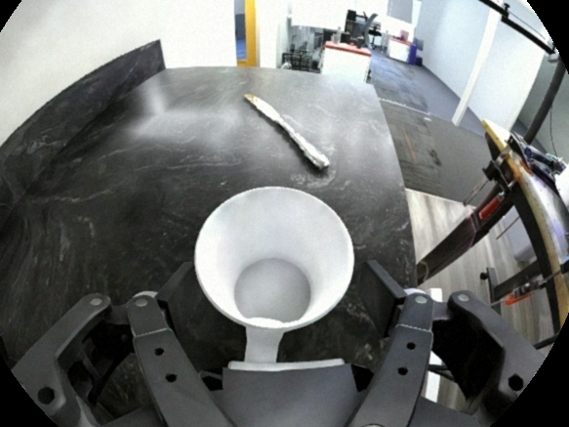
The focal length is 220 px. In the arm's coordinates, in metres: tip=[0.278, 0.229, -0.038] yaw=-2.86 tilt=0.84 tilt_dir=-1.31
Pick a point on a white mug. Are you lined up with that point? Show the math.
White mug: pixel (250, 272)
Spot straight below the gripper: (277, 291)
Gap right in the picture ≈ -0.022 m
Gap up in the picture ≈ 0.016 m
Picture right, in the arm's axes = (cos(yaw), sin(yaw)) = (cos(-2.86), sin(-2.86)) = (-0.961, -0.278)
Picture up, in the arm's axes = (-sin(yaw), cos(yaw)) = (0.278, -0.961)
Move = gap right × picture right + gap up × picture up = -0.022 × (-0.961, -0.278) + 0.016 × (0.278, -0.961) = (0.026, -0.009) m
Target = tip + move = (0.278, 0.229) + (0.026, -0.009) = (0.304, 0.220) m
Length of the move = √(0.026² + (-0.009)²) = 0.028 m
Lined up (within 0.02 m)? 0.028 ≥ 0.02, so no
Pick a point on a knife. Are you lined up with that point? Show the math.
Knife: pixel (310, 152)
Spot straight below the gripper: (277, 291)
Gap right in the picture ≈ 0.040 m
Gap up in the picture ≈ 0.158 m
Picture right, in the arm's axes = (cos(yaw), sin(yaw)) = (cos(-2.86), sin(-2.86)) = (-0.961, -0.278)
Picture up, in the arm's axes = (-sin(yaw), cos(yaw)) = (0.278, -0.961)
Move = gap right × picture right + gap up × picture up = 0.040 × (-0.961, -0.278) + 0.158 × (0.278, -0.961) = (0.005, -0.163) m
Target = tip + move = (0.278, 0.229) + (0.005, -0.163) = (0.283, 0.066) m
Length of the move = √(0.005² + (-0.163)²) = 0.163 m
Lined up (within 0.02 m)? 0.163 ≥ 0.02, so no
